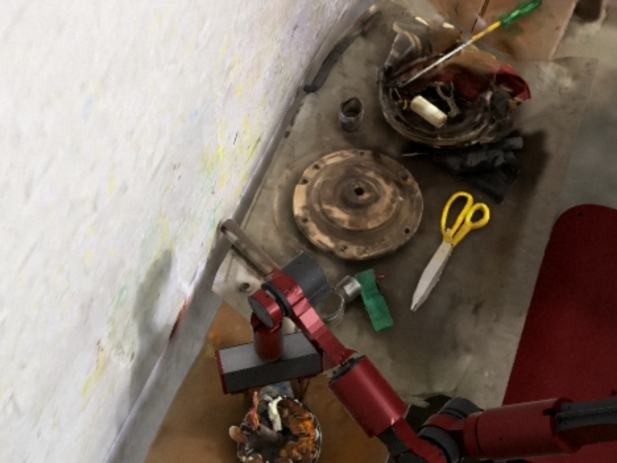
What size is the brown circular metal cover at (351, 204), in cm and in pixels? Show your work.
Actual size ≈ 22.3 cm
Edge pixels: (293, 204), (422, 204)
Size in the image = 422 - 293 = 129 px
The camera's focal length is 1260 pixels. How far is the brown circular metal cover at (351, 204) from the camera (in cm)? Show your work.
Depth = focal length * actual size / size in the image = 1260 * 22.3 / 129 = 217.8 cm
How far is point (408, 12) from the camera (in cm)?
241.9
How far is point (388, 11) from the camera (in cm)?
242.4
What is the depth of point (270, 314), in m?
1.748
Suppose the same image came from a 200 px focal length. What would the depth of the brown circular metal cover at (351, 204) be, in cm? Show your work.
Depth = focal length * actual size / size in the image = 200 * 22.3 / 129 = 34.6 cm
